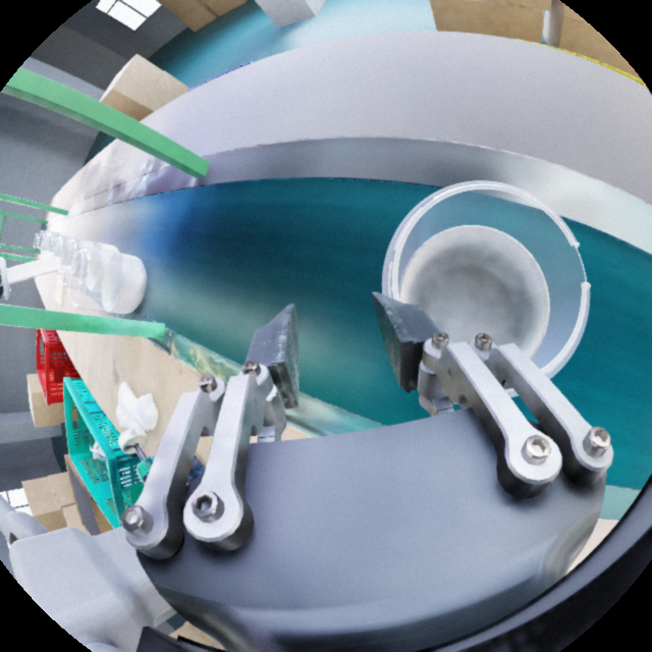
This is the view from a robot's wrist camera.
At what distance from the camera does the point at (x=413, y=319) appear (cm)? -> 10 cm
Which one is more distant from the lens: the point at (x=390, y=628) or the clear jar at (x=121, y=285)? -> The clear jar at (x=121, y=285)
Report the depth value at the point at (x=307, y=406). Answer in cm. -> 41 cm
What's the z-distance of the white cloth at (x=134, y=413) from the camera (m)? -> 0.59 m
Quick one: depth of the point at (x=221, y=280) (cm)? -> 51 cm
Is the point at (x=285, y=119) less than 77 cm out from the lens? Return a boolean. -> True
